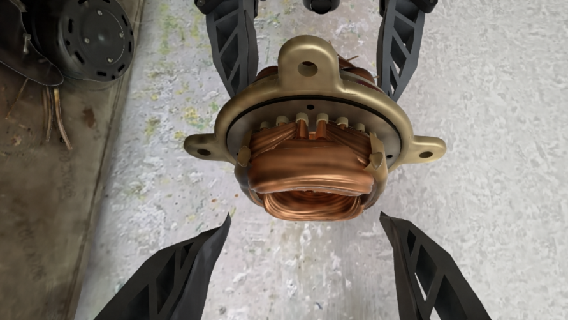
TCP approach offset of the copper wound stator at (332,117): 0.5 inches
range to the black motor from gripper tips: 10.9 inches
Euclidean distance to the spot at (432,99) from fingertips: 11.9 inches
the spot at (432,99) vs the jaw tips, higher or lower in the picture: higher
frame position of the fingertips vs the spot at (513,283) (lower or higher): higher
